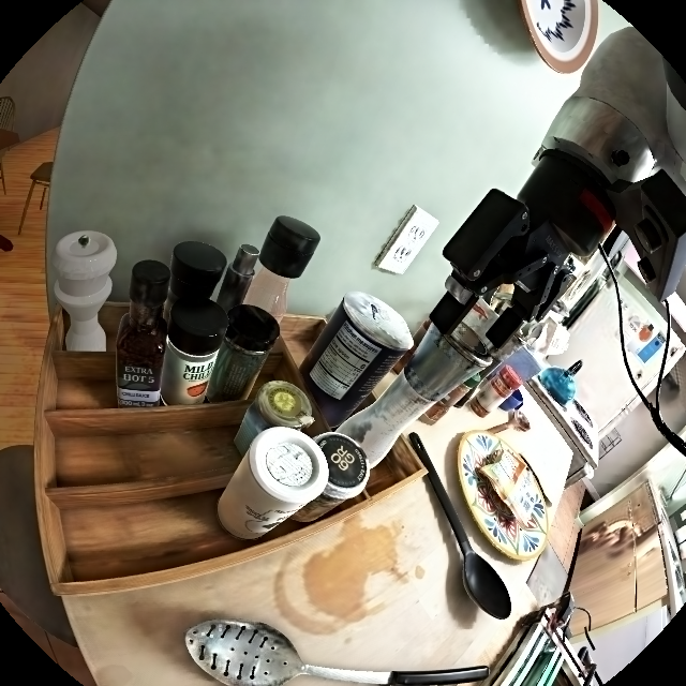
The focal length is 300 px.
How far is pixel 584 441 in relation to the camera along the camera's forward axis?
89.9cm

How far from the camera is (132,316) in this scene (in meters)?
0.16

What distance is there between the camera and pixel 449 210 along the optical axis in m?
0.43

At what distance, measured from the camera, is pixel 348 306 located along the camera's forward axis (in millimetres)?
279

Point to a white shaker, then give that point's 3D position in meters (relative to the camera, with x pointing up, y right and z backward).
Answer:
(271, 483), at (-0.075, -0.038, -0.143)

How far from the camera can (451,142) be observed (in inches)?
12.88

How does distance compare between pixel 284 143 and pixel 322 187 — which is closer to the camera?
pixel 284 143

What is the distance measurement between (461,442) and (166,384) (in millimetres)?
433

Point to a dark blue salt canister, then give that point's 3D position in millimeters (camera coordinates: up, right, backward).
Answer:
[358, 359], at (-16, 14, -276)

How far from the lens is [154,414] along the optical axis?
8.11 inches

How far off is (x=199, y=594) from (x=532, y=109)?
2.449ft

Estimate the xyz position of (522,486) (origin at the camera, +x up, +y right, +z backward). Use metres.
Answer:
(-0.251, 0.314, -0.411)

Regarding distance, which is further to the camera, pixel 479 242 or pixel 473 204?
pixel 473 204

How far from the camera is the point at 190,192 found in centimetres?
24.0

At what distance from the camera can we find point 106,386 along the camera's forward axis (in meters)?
0.22

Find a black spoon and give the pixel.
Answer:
(475, 567)

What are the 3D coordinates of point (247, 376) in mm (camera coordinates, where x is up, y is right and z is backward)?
(-31, -87, -258)

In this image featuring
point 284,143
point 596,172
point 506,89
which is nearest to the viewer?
point 596,172

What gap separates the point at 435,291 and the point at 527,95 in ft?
1.41

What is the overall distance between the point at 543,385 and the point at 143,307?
55.35 inches
